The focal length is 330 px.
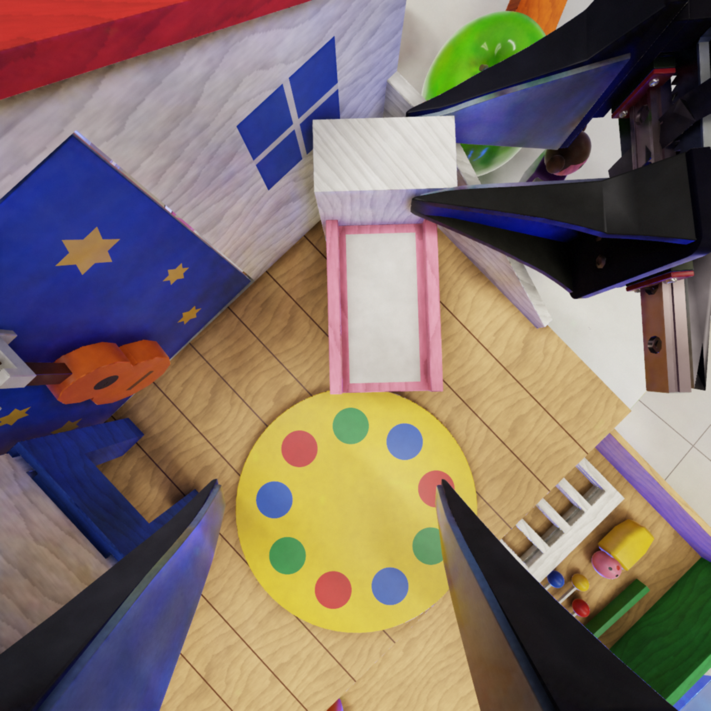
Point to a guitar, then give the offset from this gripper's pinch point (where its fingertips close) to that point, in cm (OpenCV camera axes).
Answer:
(71, 379), offset (-9.0, -3.2, 1.2)

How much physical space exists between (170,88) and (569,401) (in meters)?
0.216

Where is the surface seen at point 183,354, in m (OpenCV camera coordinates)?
(-0.098, 0.000, 0.191)

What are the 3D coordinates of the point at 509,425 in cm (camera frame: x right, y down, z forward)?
(8.7, 3.9, 18.9)

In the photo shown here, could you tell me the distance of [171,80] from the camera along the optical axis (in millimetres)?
76

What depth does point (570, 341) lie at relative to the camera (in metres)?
0.245

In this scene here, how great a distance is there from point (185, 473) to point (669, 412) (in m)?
1.281

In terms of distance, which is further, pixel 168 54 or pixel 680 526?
pixel 680 526

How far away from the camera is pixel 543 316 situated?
18.0cm

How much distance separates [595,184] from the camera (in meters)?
0.102

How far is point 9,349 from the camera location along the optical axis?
0.092m

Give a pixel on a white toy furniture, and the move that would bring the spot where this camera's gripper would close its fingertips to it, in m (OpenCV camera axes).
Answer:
[351, 193], offset (0.006, -0.098, 0.015)

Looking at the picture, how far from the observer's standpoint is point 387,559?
18.1cm

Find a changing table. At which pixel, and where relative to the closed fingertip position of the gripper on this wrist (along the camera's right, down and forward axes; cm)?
(404, 316), offset (2.8, -5.7, 4.0)

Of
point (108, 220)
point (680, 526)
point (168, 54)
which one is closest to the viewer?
point (168, 54)

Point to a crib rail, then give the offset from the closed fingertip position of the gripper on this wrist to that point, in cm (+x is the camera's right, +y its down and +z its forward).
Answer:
(535, 566), offset (12.6, 9.9, 11.7)

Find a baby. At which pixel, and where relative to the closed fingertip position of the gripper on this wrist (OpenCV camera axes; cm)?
[617, 546], offset (17.8, 8.4, 11.4)

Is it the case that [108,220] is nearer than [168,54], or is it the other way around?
[168,54]

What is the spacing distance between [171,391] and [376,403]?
116 millimetres

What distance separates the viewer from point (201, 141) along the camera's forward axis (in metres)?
0.094

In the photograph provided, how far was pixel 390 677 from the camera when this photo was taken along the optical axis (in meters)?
0.228

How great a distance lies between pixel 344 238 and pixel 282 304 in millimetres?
64
